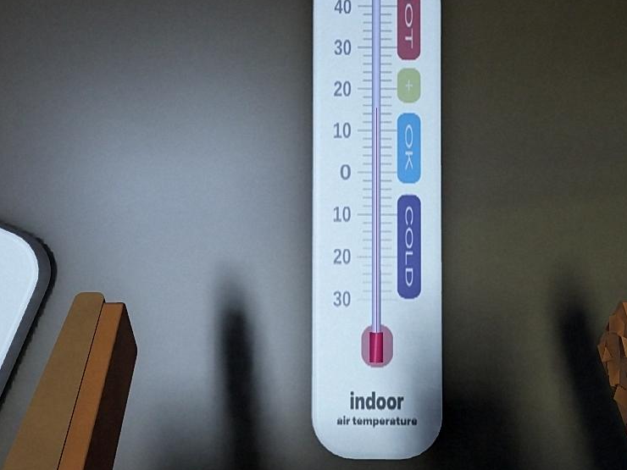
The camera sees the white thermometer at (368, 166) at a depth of 17.1 centimeters.
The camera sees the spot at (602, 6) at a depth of 18.1 centimeters.
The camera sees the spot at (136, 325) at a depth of 17.8 centimeters.
